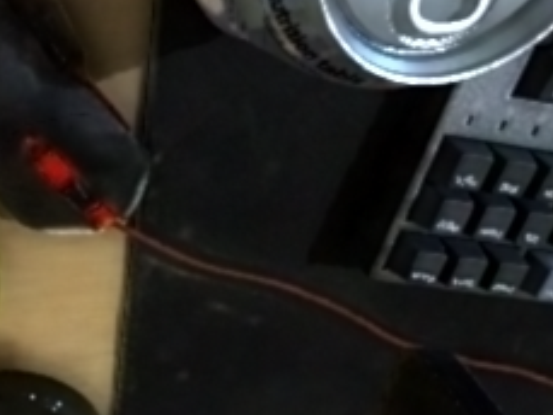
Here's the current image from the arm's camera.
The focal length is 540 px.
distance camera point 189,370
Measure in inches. I'd say 12.0 inches.
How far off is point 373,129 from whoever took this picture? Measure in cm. The depth is 26.4 centimeters.
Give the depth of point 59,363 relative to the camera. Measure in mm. That's 281 millimeters.
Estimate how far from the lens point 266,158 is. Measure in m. Its depth is about 0.254 meters.
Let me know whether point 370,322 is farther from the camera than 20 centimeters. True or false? True
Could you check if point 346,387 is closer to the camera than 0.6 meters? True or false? True
